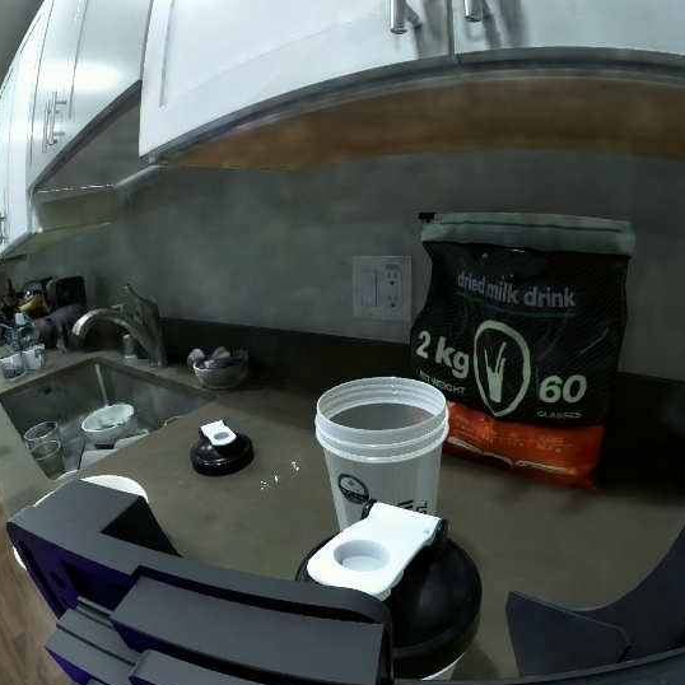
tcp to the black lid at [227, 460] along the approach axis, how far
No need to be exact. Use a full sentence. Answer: In the pointing direction, the distance still to close between the jaws and the black lid at [227, 460] is 31 centimeters.
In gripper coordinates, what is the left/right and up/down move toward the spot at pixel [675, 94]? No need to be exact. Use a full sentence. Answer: The in-plane displacement from the gripper axis to the spot at pixel [675, 94] amounts to 21 centimeters to the right and 28 centimeters up.
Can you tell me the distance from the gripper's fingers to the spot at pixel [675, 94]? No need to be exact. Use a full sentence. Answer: The separation between the fingertips and the spot at pixel [675, 94] measures 39 centimeters.
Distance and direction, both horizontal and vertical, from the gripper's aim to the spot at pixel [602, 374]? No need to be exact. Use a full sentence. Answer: The lateral and vertical move bringing the gripper in line with the spot at pixel [602, 374] is 20 centimeters to the right and 1 centimeter up.
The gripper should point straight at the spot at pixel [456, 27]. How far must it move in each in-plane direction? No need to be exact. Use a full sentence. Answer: To line the gripper up with the spot at pixel [456, 27], it should move 2 centimeters to the right and 31 centimeters up.
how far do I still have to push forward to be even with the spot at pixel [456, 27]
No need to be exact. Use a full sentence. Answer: Looking down the gripper's axis, the fingertips are behind the spot at pixel [456, 27] by 18 centimeters.
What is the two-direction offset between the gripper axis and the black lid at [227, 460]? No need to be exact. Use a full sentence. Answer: Aligning the claw with the black lid at [227, 460] in the end effector's frame takes 26 centimeters to the left and 13 centimeters down.
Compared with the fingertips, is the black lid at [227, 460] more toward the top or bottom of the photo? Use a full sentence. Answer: The black lid at [227, 460] is closer to the top edge than the fingertips.
